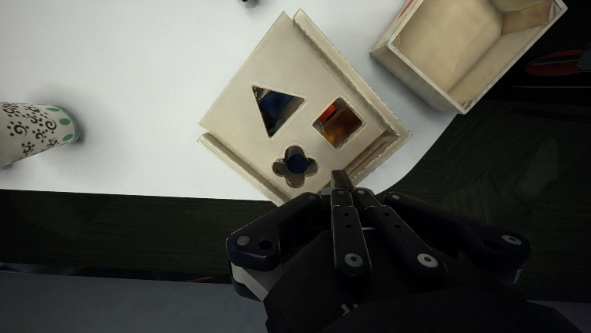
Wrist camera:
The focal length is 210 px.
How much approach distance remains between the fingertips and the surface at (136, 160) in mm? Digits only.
170
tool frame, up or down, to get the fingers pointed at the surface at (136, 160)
down
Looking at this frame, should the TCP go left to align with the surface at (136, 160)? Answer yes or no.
Yes
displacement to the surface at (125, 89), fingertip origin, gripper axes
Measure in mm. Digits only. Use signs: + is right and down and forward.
(-291, -67, +170)
